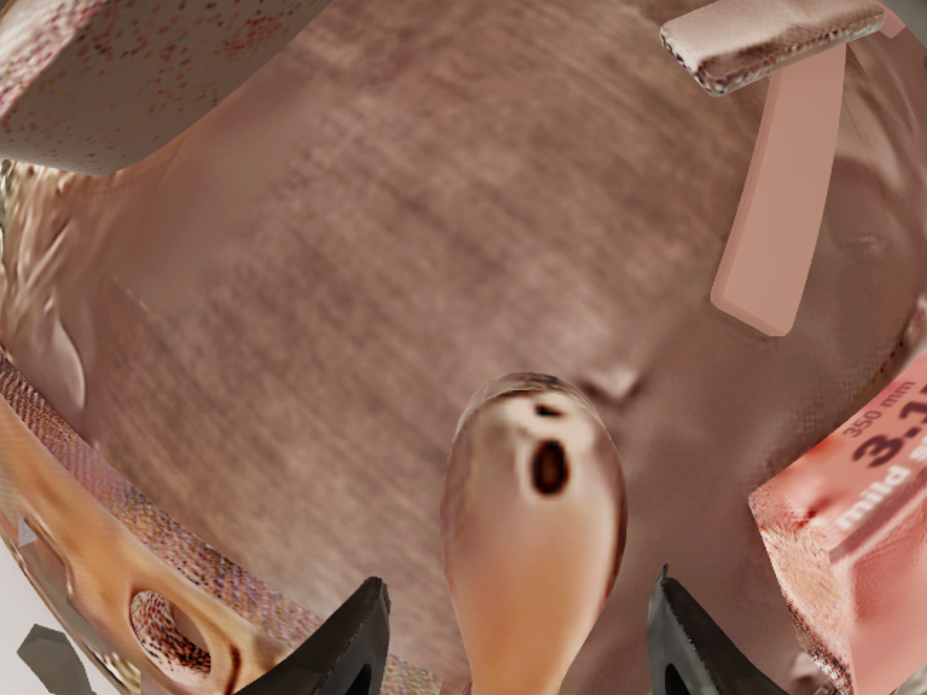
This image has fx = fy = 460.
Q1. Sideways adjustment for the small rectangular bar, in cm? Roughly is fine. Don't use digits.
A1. Six centimetres to the right.

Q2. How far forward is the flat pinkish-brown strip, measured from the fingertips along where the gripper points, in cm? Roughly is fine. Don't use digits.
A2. Five centimetres.

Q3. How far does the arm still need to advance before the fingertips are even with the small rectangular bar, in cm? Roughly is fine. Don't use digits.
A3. Five centimetres.

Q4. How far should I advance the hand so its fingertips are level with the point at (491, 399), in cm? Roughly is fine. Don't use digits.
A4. Two centimetres.

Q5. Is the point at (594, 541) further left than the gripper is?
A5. No.

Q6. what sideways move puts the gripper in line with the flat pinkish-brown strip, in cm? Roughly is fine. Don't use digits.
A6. Seven centimetres to the right.

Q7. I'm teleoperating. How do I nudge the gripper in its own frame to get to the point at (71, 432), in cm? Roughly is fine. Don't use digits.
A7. Sixteen centimetres to the left, then two centimetres up, then two centimetres forward.

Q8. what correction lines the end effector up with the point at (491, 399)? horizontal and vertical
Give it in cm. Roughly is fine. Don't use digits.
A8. One centimetre to the left, then four centimetres up.

